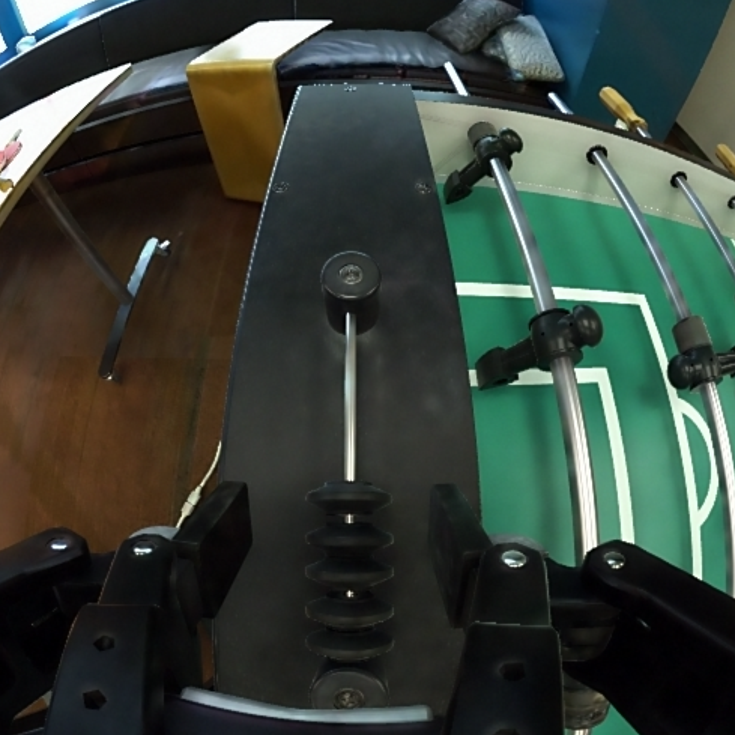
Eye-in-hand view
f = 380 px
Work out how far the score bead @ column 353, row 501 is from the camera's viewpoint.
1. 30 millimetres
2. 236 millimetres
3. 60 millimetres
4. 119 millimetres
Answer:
4.
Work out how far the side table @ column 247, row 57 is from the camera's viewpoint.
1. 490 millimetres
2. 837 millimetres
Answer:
2.
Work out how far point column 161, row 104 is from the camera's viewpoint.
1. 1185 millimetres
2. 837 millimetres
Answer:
1.
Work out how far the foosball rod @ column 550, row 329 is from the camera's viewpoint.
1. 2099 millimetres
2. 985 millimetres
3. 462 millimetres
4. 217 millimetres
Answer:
4.
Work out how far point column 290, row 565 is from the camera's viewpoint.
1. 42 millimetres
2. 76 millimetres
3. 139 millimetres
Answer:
3.
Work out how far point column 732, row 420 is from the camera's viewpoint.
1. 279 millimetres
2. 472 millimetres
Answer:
1.
